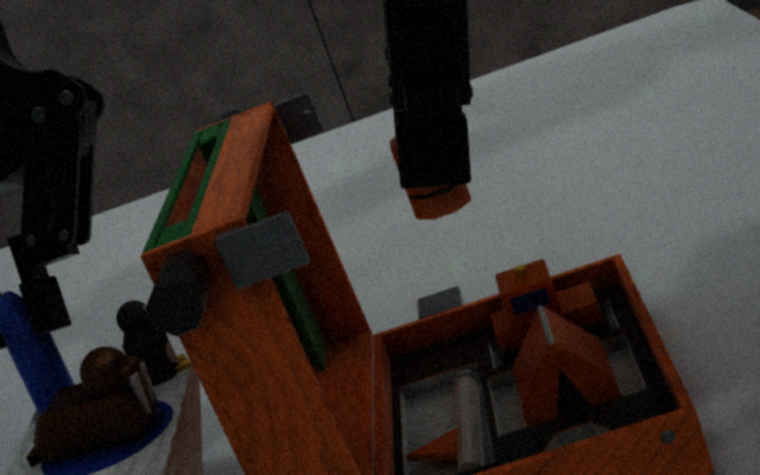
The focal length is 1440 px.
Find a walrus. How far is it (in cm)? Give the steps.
Position in the image: (116, 415)
Edge pixels: (41, 414), (151, 385)
Size in the image = √((151 − 41)² + (414 − 385)²) = 114 px
True size ≈ 3.3 cm
Distance from the camera = focal length × true size / size in the image = 1440 × 3.3 / 114 = 41.7 cm
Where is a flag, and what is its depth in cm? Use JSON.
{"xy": [467, 445], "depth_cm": 41.4}
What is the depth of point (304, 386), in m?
0.367
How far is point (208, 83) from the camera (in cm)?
138.6
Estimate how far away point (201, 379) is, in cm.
36.6
